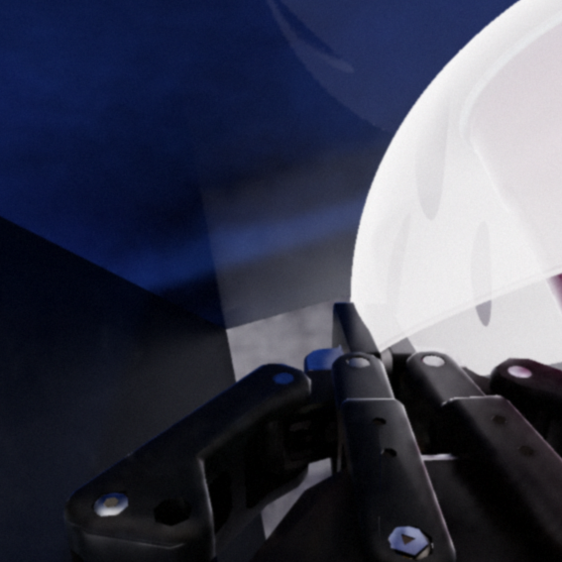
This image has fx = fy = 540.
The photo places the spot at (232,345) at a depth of 42 cm.
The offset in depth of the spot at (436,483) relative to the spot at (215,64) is -7 cm.
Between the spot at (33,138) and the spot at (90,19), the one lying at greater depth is the spot at (33,138).
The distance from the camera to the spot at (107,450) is 23 cm.
